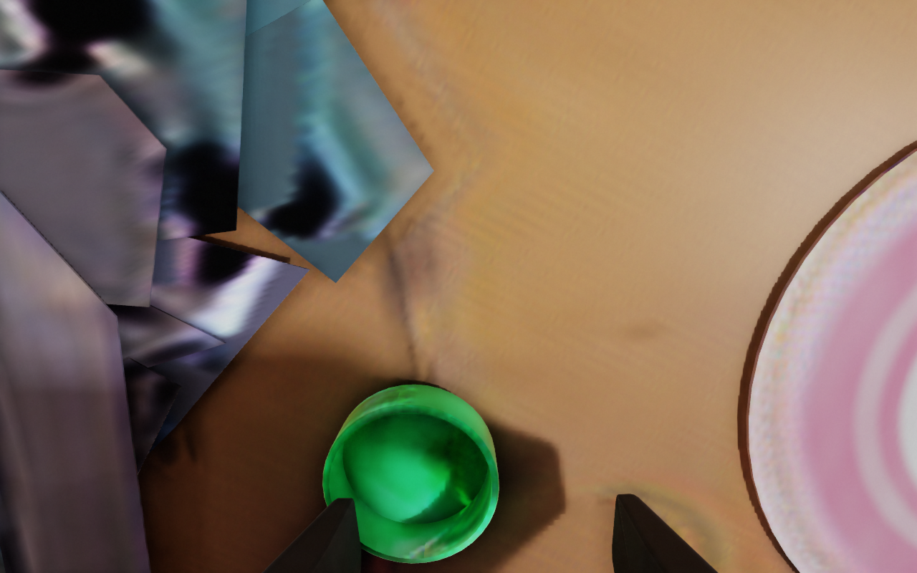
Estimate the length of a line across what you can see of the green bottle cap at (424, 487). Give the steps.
Actual size ≈ 3.1 cm
Endpoints: (358, 405), (470, 543)
Size in the image = √((470 - 358)² + (543 - 405)²) = 178 px
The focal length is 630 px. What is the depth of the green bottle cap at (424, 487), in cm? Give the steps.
Distance from the camera = focal length × actual size / size in the image = 630 × 3.1 / 178 = 11.0 cm
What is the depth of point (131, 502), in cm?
11.0
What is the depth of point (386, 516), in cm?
11.8
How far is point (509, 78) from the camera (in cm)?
10.1
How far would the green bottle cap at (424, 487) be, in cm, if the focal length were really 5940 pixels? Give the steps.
Distance from the camera = focal length × actual size / size in the image = 5940 × 3.1 / 178 = 103.4 cm
